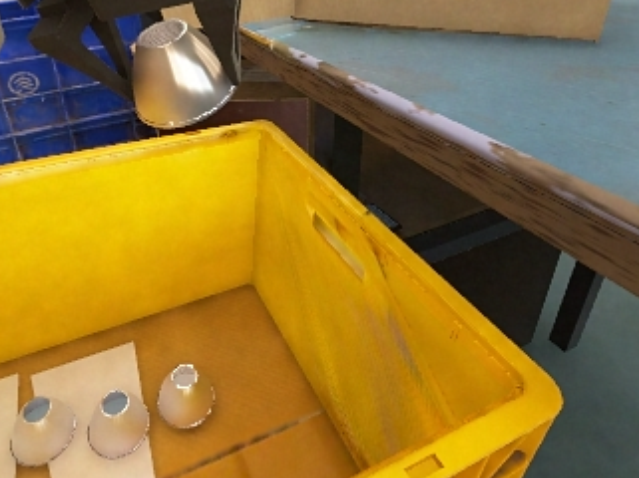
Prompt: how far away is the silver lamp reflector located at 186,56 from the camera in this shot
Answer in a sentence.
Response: The silver lamp reflector located at 186,56 sits about 22.6 centimetres away.

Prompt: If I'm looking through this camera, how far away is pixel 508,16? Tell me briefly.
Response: Maybe 47.7 centimetres.

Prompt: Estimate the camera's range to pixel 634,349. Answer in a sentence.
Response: It's about 126.7 centimetres away.

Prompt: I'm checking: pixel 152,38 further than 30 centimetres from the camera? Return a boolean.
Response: false

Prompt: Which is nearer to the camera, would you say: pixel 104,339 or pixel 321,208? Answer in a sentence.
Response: The closer one is pixel 321,208.

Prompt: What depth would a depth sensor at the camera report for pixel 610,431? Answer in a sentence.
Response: I'd estimate 111.0 centimetres.

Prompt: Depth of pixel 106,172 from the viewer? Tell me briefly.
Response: 48.5 centimetres or so.

